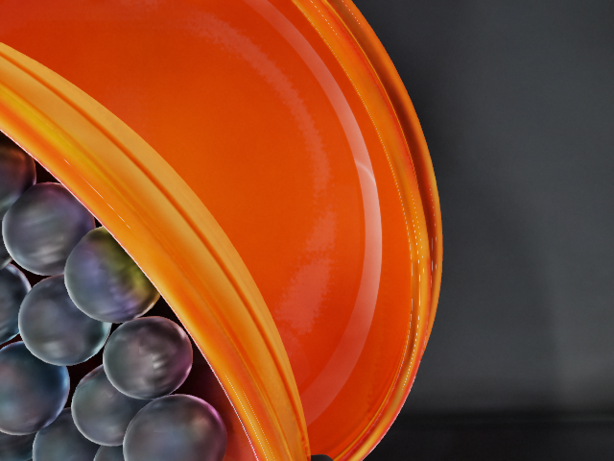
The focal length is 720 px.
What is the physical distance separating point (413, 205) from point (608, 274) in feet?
0.302

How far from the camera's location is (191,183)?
0.198 m

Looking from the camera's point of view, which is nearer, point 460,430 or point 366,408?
point 366,408

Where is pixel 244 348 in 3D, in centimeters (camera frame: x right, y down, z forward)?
(-0.7, 1.4, 8.4)

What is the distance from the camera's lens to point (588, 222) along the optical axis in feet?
0.608

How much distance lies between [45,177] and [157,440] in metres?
0.053

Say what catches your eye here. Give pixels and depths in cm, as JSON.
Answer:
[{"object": "dark round berry", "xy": [160, 354], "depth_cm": 13.0}]

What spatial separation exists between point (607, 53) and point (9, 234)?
0.136 m

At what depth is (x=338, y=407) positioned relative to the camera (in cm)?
17.1

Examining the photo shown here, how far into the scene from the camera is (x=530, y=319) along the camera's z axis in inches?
7.93

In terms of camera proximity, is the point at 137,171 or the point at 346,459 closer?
the point at 137,171

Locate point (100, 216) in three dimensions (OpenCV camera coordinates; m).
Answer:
(-0.021, -0.001, 0.075)

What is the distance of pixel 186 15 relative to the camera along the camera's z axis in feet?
0.569

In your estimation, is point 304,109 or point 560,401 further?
point 560,401

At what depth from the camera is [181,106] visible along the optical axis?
0.188 m

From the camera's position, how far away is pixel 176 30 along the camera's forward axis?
178mm

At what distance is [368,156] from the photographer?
0.529ft
